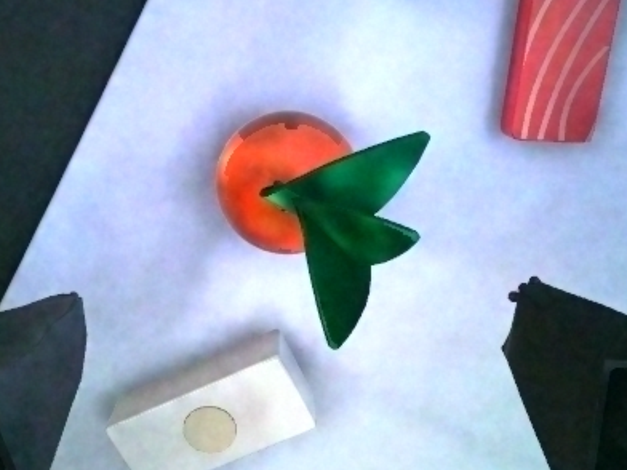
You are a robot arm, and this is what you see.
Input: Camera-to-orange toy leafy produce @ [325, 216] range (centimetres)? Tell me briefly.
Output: 13.3 centimeters.
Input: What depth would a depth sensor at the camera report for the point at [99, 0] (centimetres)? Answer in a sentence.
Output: I'd estimate 19.1 centimeters.
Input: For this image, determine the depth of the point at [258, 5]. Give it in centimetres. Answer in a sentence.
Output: The camera is 18.8 centimeters from the point at [258, 5].
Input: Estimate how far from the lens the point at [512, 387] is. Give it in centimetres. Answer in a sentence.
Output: The camera is 23.6 centimeters from the point at [512, 387].
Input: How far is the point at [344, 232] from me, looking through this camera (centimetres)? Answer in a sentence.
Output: The camera is 13.2 centimeters from the point at [344, 232].
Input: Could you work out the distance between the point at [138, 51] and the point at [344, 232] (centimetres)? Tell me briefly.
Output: Roughly 10.5 centimeters in a straight line.
